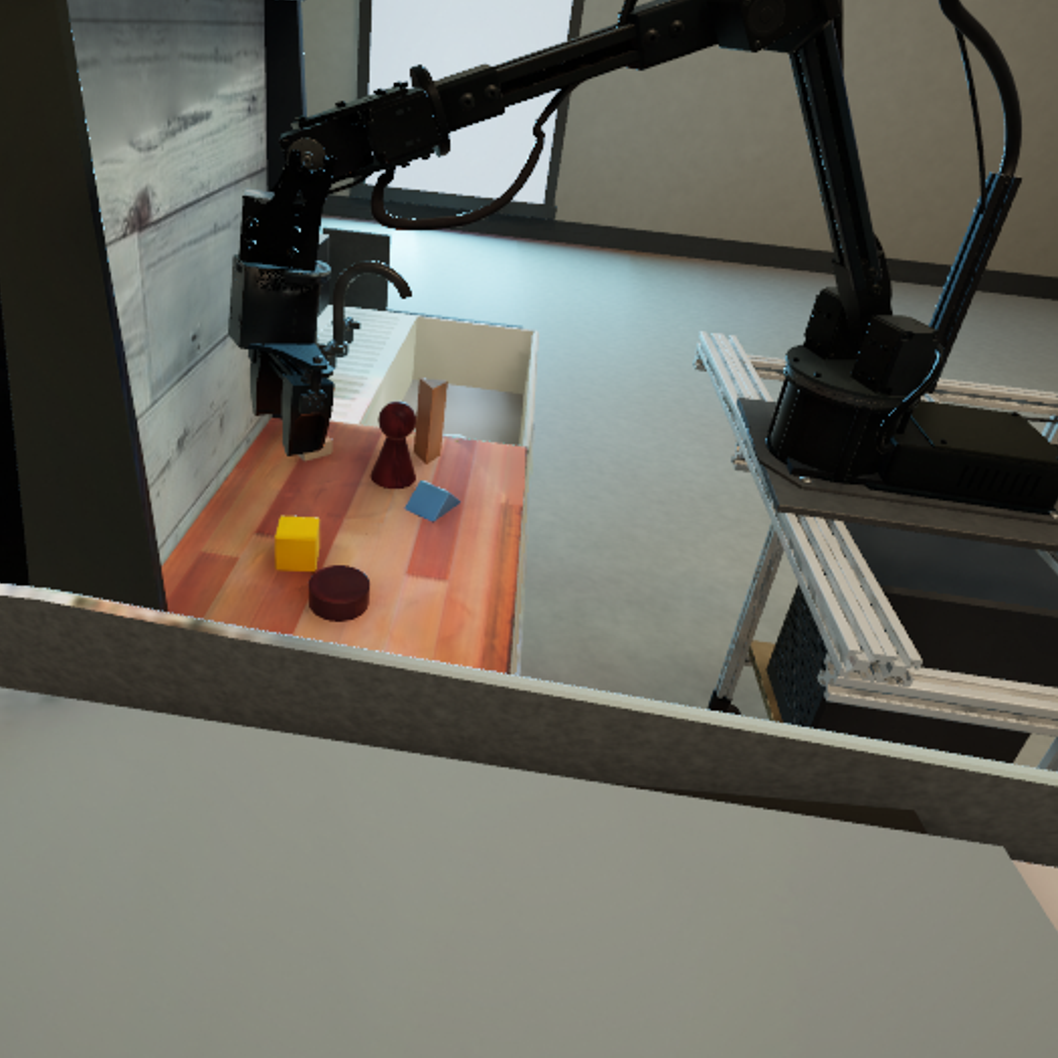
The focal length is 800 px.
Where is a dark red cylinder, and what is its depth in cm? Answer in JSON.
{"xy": [346, 596], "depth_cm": 52.0}
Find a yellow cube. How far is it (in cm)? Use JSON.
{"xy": [295, 544], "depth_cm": 55.4}
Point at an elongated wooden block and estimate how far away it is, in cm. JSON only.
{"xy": [425, 439], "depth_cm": 70.9}
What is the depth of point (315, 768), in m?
0.207
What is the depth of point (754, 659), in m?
1.078
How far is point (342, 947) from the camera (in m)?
0.168
